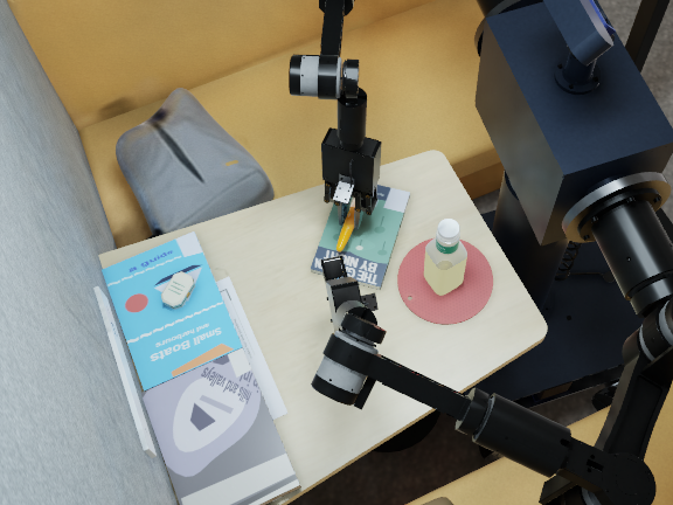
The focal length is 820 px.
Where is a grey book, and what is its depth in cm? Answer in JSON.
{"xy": [224, 410], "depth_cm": 140.6}
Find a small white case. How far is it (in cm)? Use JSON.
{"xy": [174, 301], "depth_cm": 147.5}
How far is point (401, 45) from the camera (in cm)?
213.1
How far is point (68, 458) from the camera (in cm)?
82.9
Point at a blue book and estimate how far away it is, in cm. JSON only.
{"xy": [140, 285], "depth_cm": 151.6}
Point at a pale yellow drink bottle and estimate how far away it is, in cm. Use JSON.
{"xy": [442, 275], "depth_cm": 141.8}
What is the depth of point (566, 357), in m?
1.92
